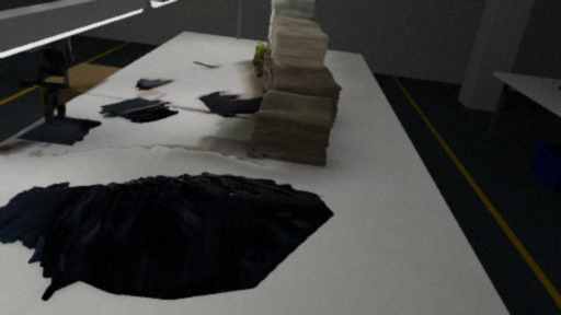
the surface at (307, 46) depth from viewpoint: 8.5 ft.
viewer distance to the surface at (33, 202): 4.6 ft.
the surface at (83, 266) z distance from camera: 3.8 ft.
